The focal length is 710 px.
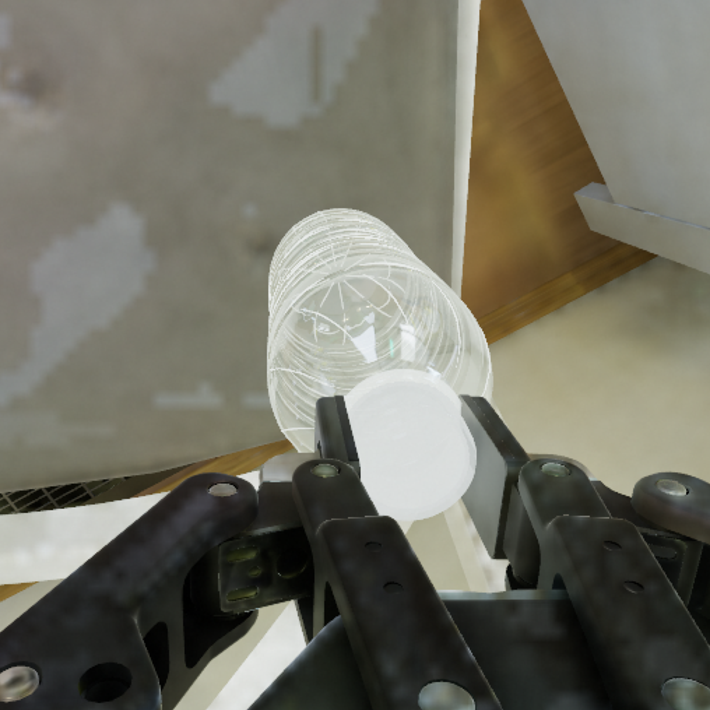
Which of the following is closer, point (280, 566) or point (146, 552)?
point (146, 552)

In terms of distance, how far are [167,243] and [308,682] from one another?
0.289m

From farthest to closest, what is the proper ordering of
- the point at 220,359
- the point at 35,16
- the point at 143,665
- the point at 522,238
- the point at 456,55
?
the point at 522,238
the point at 220,359
the point at 456,55
the point at 35,16
the point at 143,665

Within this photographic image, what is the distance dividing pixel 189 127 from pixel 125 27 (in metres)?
0.049

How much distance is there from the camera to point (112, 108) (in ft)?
1.042

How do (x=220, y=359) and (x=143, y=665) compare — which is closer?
(x=143, y=665)

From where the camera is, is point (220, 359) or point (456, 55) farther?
point (220, 359)

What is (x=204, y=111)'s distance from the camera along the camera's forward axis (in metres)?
0.322

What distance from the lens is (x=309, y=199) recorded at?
1.124 ft

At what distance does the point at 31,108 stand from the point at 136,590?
0.294 metres

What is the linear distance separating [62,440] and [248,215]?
0.522 ft

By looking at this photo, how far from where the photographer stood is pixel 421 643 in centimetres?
7.9

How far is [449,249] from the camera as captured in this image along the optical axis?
14.46 inches

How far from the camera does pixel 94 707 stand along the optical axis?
0.073m

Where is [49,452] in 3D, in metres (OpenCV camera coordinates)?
(-0.168, 0.053, 0.374)

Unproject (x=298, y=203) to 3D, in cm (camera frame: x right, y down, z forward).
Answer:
(-2.8, -7.3, 34.3)

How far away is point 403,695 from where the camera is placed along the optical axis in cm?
7.2

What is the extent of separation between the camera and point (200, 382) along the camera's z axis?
369mm

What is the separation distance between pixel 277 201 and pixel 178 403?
4.66 inches

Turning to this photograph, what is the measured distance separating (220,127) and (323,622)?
0.892 ft

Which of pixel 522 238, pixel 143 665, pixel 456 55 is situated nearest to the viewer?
pixel 143 665

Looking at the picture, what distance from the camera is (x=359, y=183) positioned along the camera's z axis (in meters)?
0.343

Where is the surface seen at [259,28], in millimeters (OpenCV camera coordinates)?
(-43, -143, 314)
